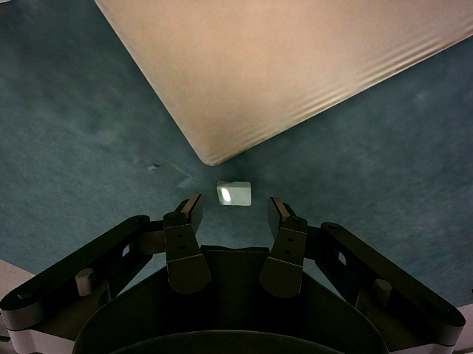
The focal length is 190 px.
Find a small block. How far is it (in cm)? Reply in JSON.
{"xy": [229, 198], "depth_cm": 16.3}
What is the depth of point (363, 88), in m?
0.117
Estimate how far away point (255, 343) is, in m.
0.023
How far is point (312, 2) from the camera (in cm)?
9.6
